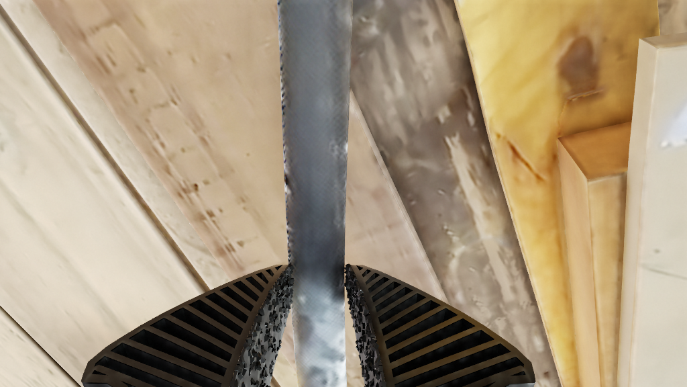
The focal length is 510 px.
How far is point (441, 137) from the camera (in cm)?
20.6
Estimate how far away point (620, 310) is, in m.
0.18
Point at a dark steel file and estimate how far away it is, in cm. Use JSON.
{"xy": [323, 54], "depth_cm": 10.0}
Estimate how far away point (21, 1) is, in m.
0.18
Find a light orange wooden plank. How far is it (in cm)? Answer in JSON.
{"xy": [594, 316], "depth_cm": 19.1}
